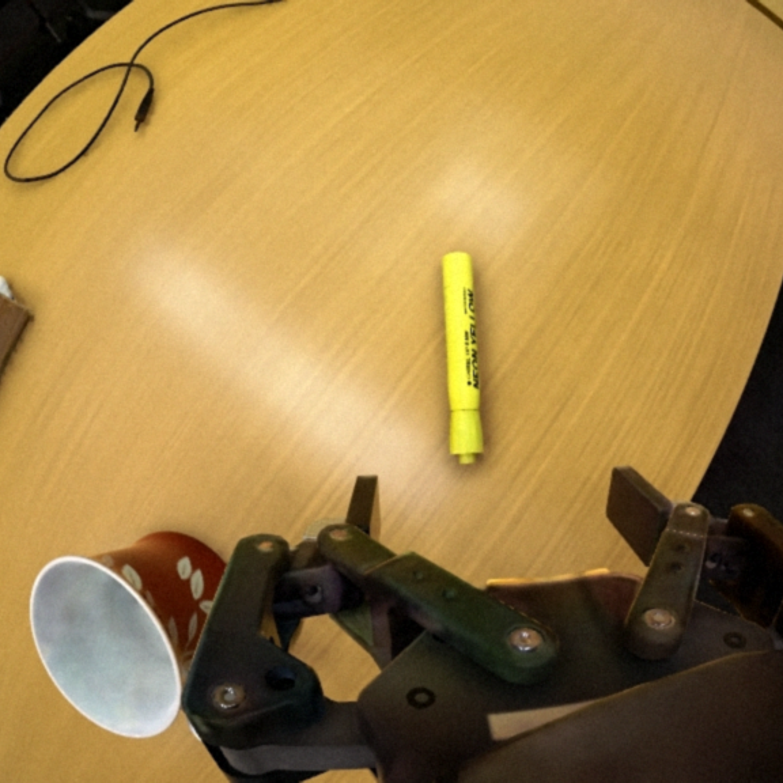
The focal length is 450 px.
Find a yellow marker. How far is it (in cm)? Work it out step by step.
Position in the image: (465, 382)
Edges: (456, 252), (465, 410)
Size in pixels = sqrt((465 - 456)**2 + (410 - 252)**2) = 158 px
Real size ~ 9.1 cm
Depth = focal length * real size / size in pixels = 450 * 9.1 / 158 = 25.9 cm
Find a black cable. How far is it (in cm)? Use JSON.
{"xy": [140, 110], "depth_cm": 25.9}
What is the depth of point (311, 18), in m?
0.29
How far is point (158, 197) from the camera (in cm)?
25.9
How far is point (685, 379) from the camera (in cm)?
26.7
